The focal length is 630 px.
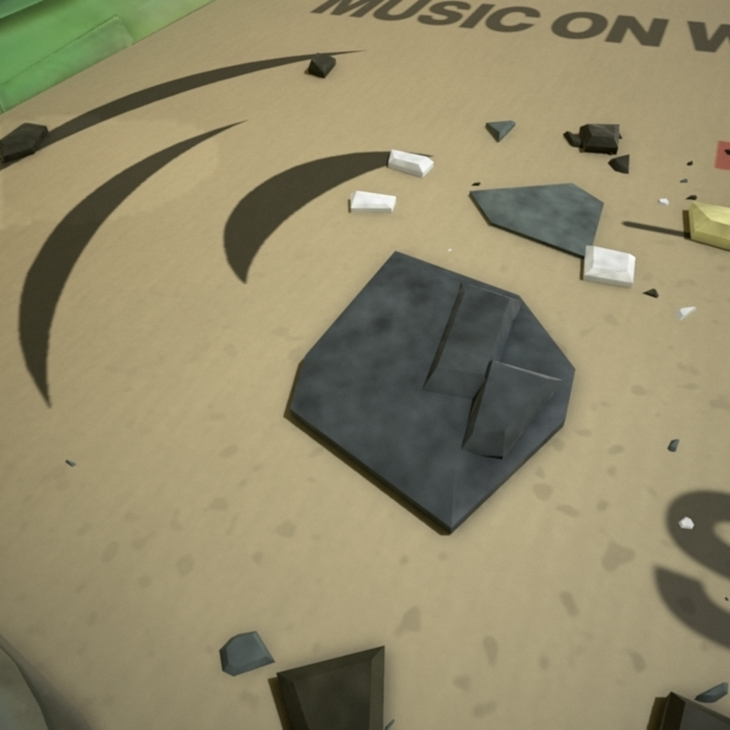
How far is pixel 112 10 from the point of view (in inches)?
14.98

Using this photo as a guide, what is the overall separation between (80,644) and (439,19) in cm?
38.9

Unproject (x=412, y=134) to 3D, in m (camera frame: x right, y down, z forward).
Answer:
(0.021, -0.102, 0.279)

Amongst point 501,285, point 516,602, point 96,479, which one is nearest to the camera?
point 516,602

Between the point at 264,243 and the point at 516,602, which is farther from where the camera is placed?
the point at 264,243

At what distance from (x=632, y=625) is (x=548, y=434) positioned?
4.6 centimetres

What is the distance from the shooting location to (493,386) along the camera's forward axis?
0.16 m

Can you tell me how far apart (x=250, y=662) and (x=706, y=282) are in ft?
0.56

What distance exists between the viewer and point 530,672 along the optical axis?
0.390 feet

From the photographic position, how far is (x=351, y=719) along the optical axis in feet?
0.36

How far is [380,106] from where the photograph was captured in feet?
0.99

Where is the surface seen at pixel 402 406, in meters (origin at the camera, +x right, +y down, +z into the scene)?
(0.009, 0.011, 0.159)

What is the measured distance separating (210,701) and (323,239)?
0.15 meters

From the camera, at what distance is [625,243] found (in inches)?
8.43

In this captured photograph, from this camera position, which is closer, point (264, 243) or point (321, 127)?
point (264, 243)

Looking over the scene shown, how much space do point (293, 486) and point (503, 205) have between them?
135 millimetres

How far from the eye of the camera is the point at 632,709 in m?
0.11

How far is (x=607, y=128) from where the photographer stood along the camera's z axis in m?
0.26

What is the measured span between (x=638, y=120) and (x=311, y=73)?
16.6 cm

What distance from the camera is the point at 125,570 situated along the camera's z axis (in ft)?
0.45

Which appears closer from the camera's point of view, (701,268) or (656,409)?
(656,409)

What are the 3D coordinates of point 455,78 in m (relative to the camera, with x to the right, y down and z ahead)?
(0.046, -0.146, 0.321)

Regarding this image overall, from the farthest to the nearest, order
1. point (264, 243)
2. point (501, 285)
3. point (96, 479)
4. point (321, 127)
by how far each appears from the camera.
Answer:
1. point (321, 127)
2. point (264, 243)
3. point (501, 285)
4. point (96, 479)
